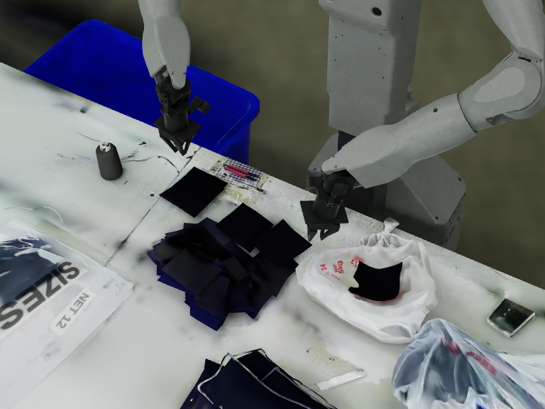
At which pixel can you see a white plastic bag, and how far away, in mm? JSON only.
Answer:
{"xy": [394, 327], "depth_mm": 2391}

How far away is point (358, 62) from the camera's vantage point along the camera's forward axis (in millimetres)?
2630

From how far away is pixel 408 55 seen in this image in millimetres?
2664

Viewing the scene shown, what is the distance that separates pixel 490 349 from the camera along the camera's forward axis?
91.20 inches

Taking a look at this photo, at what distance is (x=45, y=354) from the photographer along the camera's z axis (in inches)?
96.24

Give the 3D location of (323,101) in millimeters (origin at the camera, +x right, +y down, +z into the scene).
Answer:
(201, -402, 4062)

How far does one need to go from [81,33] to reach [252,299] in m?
1.579

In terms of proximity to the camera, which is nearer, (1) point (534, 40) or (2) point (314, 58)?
(1) point (534, 40)

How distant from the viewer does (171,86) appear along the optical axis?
244.3cm

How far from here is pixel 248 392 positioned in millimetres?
2293

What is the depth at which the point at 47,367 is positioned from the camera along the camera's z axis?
7.948 feet

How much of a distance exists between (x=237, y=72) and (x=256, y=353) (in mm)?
1973

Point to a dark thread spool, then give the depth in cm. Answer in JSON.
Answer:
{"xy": [113, 170], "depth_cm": 276.7}

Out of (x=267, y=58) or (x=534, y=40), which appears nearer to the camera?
(x=534, y=40)

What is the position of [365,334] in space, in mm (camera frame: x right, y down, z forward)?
(221, 309, 2471)

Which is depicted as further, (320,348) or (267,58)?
(267,58)

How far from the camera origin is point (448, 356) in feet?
7.550

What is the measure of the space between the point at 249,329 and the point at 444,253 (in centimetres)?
53.6

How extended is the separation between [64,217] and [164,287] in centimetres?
35.5
